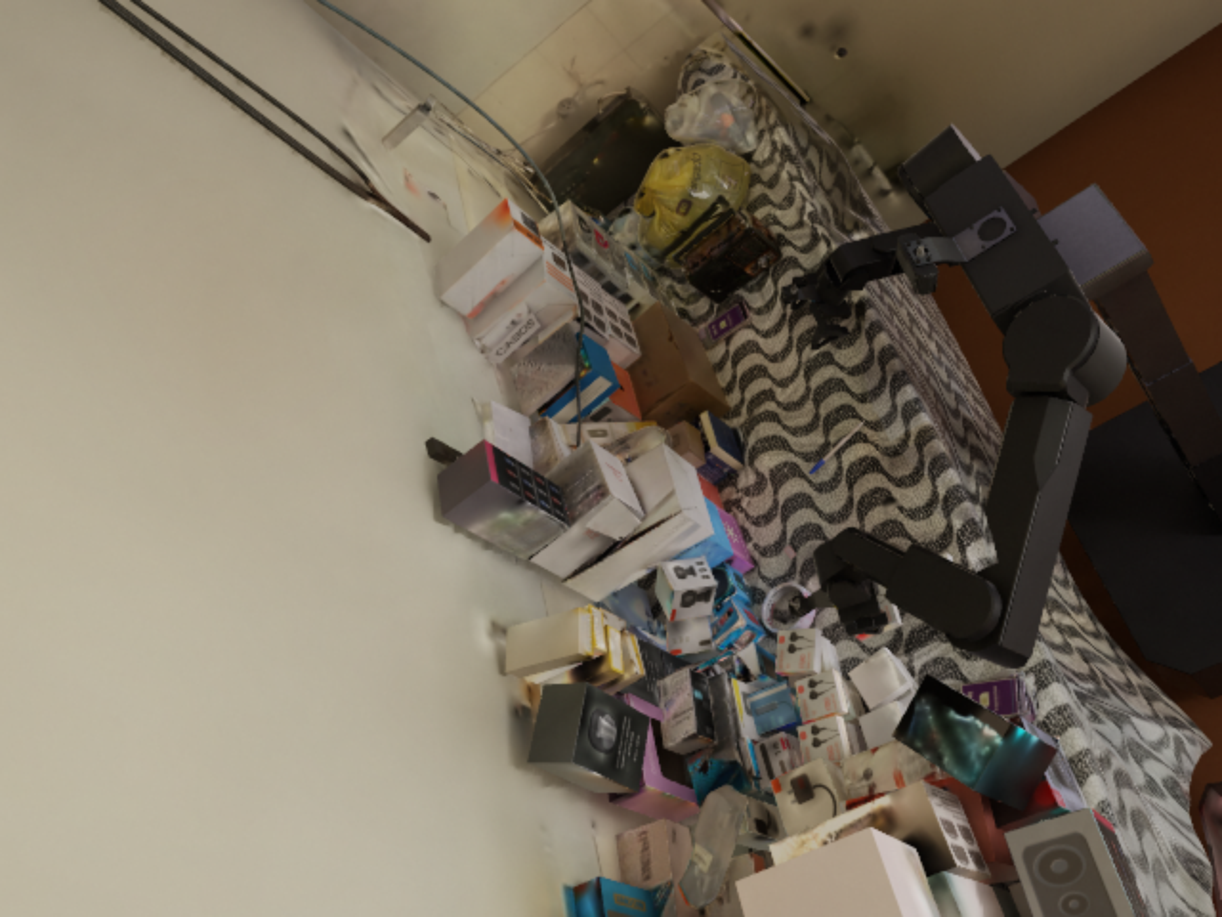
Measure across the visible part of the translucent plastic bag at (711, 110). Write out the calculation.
True size ≈ 20.5 cm
Endpoints: (670, 105), (754, 116)
Size in the image = √((754 − 670)² + (116 − 105)²) = 85 px
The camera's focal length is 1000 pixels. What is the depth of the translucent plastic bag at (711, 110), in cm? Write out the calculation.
Distance = focal length × true size / size in the image = 1000 × 20.5 / 85 = 241.2 cm
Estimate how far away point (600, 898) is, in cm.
143.6
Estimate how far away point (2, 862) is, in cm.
89.0
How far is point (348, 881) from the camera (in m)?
1.170
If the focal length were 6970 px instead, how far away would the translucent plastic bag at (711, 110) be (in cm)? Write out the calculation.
Distance = focal length × true size / size in the image = 6970 × 20.5 / 85 = 1681.0 cm
